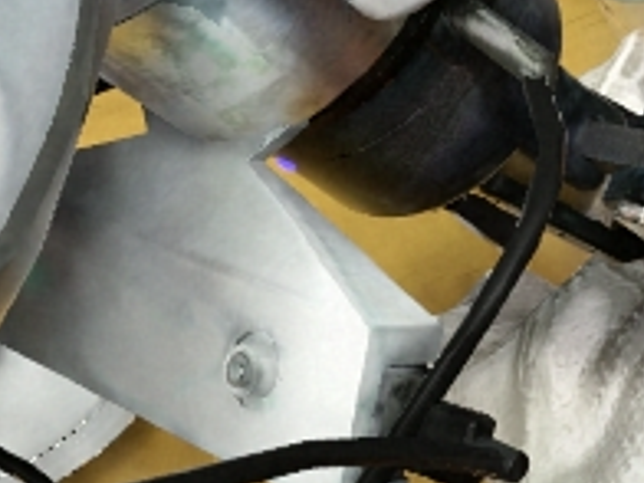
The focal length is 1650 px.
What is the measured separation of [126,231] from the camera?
349mm

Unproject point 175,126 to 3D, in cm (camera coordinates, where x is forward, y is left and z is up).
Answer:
(35.4, 3.1, 2.4)

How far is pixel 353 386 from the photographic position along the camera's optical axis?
298 mm

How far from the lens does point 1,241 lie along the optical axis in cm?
25.3

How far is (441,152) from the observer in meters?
0.36

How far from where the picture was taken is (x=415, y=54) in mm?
342

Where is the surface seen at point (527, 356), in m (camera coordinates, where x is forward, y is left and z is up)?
(0.515, -0.065, -0.036)

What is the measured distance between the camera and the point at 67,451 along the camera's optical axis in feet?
1.85

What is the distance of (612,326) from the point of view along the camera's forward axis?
20.10 inches

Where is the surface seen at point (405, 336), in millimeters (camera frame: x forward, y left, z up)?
(303, -15, -18)

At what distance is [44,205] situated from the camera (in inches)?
10.13

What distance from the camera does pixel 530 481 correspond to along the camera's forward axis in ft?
1.64
